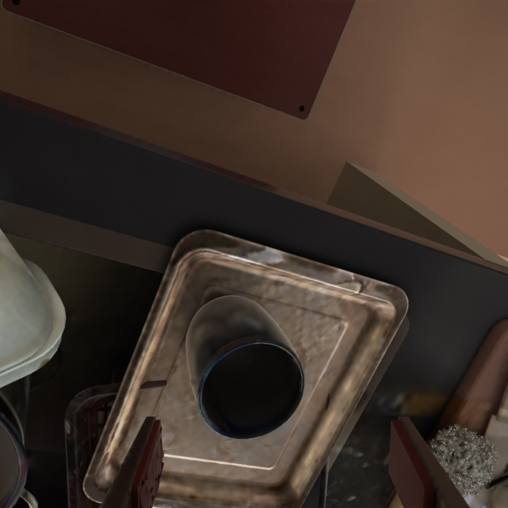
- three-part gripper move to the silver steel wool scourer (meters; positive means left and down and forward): -0.200, 0.187, 0.298
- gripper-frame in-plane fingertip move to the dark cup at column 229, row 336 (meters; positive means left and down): 0.025, 0.015
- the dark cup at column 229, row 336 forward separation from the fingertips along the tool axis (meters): 0.169
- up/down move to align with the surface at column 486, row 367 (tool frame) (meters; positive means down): 0.097
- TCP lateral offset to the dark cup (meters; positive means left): 0.025
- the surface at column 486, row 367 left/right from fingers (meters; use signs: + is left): -0.211
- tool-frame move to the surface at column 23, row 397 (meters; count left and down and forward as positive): 0.204, 0.101, 0.262
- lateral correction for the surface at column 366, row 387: right
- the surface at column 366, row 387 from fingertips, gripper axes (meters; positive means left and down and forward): -0.097, 0.114, 0.311
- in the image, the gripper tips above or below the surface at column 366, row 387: below
